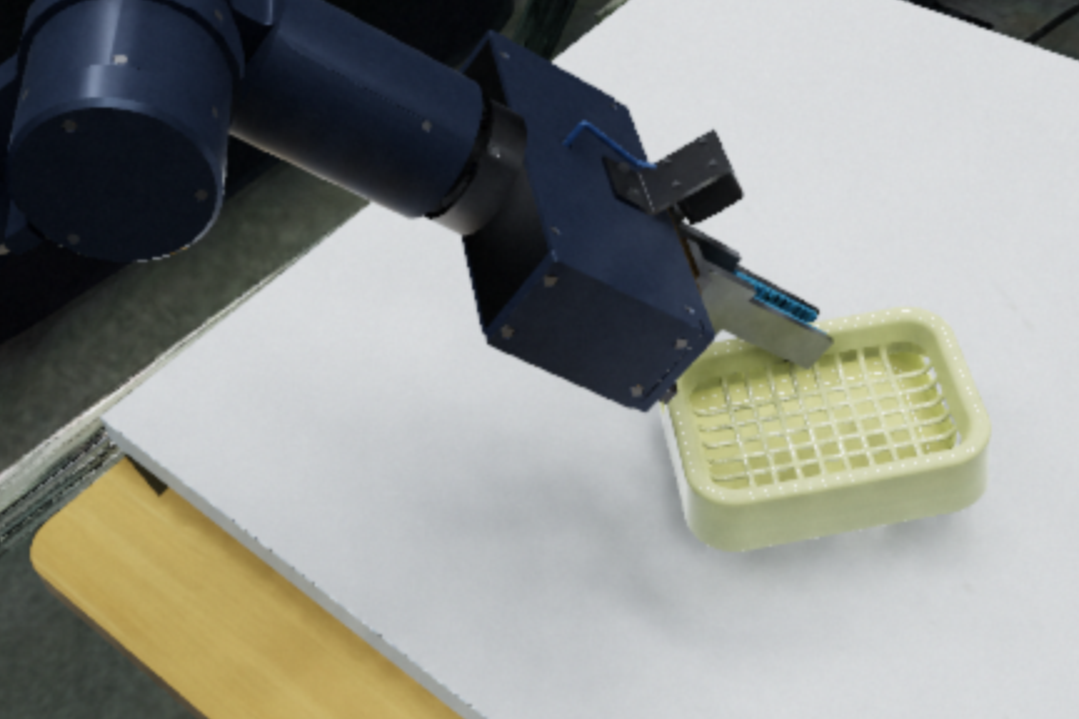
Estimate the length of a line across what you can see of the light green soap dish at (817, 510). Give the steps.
Actual span ≈ 12.5 cm
Opposite edges: (672, 456), (981, 399)
Apparent span = √((981 − 672)² + (456 − 399)²) = 314 px
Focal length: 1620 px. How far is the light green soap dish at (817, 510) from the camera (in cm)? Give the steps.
Distance from the camera = focal length × actual span / apparent span = 1620 × 12.5 / 314 = 64.5 cm
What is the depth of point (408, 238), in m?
0.886
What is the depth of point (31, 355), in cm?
186.7
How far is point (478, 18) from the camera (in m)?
2.071
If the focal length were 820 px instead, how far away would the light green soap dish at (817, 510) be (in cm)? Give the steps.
Distance from the camera = focal length × actual span / apparent span = 820 × 12.5 / 314 = 32.6 cm
